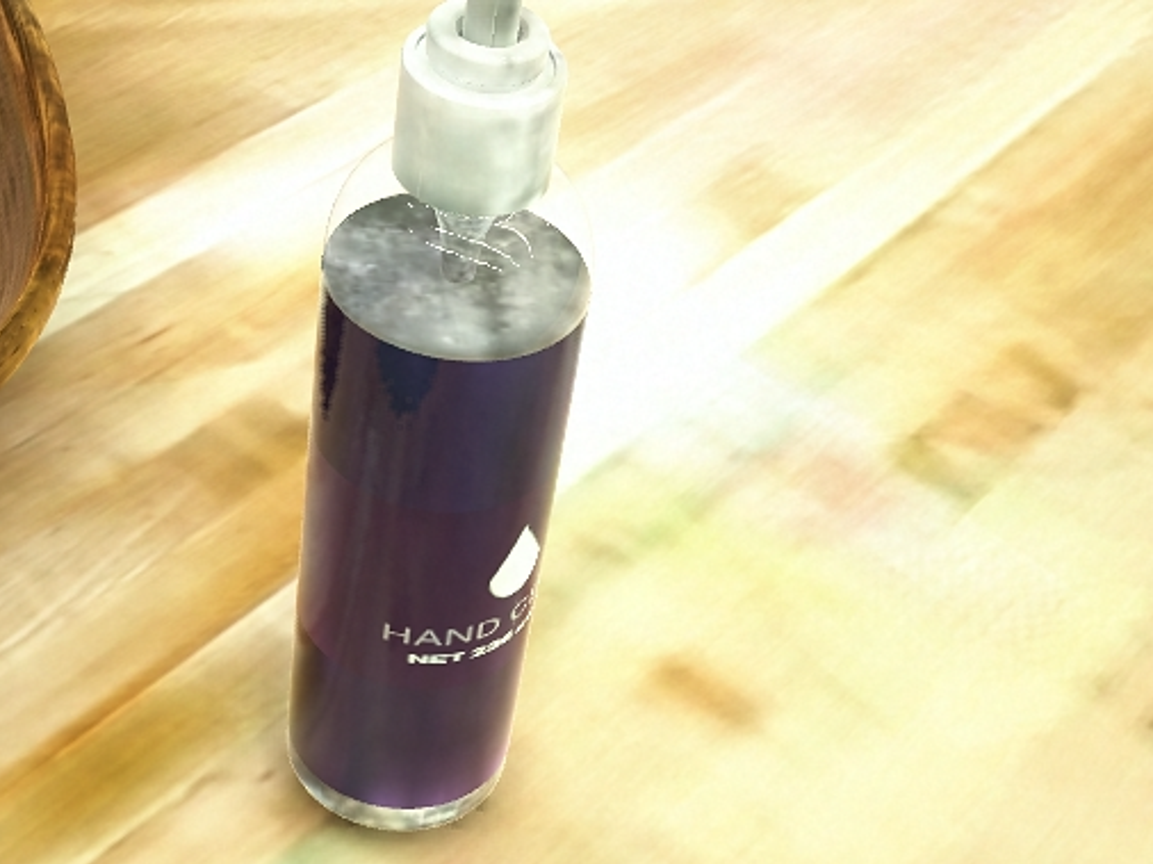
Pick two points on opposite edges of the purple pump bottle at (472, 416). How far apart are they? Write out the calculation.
Physical size ≈ 4.7 cm
Opposite edges: (310, 402), (567, 425)
Size in the image = √((567 - 310)² + (425 - 402)²) = 258 px
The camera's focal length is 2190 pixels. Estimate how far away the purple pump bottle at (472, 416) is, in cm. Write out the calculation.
Depth = focal length · physical size / size in the image = 2190 · 4.7 / 258 = 39.9 cm
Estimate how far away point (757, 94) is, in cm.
69.6
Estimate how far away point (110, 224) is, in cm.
60.2
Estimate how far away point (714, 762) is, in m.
0.492
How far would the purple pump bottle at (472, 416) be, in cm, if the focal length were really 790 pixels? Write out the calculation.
Depth = focal length · physical size / size in the image = 790 · 4.7 / 258 = 14.4 cm
